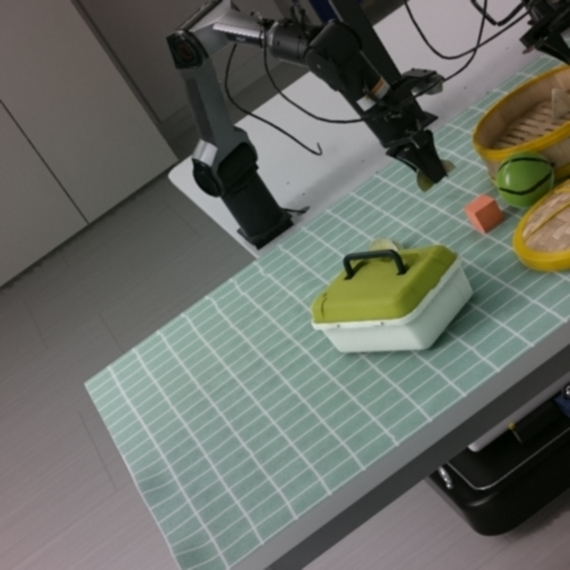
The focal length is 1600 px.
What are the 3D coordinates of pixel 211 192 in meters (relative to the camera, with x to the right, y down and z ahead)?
(-0.116, -0.145, 2.512)

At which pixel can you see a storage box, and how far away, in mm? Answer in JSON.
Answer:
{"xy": [424, 296], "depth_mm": 1921}

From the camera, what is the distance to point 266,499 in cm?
185.9

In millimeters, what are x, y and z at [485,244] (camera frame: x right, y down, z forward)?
(263, -53, 2092)

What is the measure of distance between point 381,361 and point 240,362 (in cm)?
29.5

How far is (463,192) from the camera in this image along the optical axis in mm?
2269

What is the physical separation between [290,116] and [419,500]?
2.618 ft

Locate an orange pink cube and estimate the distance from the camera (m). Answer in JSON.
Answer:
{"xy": [487, 207], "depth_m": 2.109}

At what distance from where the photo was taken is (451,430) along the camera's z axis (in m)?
1.867

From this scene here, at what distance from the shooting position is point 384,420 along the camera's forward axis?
185.8cm

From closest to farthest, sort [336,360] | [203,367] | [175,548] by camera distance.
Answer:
[175,548], [336,360], [203,367]

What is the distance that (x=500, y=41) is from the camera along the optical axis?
8.922 feet

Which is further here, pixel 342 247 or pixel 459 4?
pixel 459 4

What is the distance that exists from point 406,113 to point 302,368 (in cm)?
37.2

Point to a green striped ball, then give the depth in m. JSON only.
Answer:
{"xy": [534, 174], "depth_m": 2.062}

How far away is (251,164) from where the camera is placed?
99.48 inches

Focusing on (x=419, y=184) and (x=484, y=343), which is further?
(x=419, y=184)

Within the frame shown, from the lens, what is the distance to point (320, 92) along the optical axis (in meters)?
3.039

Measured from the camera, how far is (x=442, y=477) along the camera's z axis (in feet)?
9.666

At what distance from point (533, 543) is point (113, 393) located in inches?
34.86
